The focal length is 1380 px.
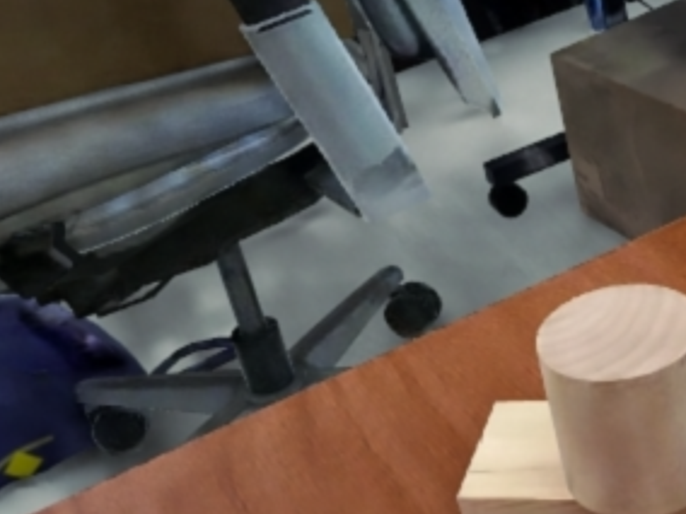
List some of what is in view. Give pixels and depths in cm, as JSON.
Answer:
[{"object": "medium cylinder", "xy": [643, 413], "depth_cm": 21.9}, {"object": "grey chair", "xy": [124, 194], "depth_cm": 108.6}]

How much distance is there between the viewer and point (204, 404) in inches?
59.24

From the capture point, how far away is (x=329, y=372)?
1.430m

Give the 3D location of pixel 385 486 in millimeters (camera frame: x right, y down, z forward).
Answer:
(9, 47, 283)

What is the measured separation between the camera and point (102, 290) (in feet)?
3.683

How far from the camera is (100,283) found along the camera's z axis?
1.136 metres

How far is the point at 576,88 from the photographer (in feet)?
5.827

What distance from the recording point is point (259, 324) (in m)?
1.387

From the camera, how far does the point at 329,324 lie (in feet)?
5.094

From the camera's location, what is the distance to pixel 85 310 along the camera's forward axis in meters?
1.116
